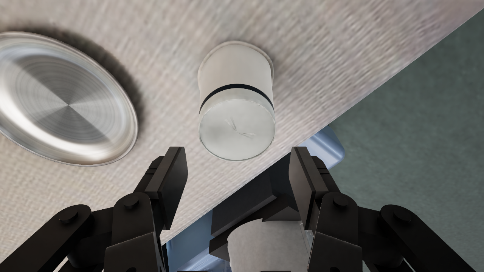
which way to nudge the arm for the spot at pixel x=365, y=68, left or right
Right
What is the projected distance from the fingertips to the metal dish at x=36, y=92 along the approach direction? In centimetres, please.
About 10.1 cm
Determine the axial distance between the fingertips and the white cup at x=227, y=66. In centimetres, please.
About 6.4 cm
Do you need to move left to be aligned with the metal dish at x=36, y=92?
Yes
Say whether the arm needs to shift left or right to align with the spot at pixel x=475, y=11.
Right
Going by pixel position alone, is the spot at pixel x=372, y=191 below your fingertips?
Yes
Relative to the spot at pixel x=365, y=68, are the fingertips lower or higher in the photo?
Lower
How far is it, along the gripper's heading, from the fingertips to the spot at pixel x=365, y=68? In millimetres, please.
About 110 mm
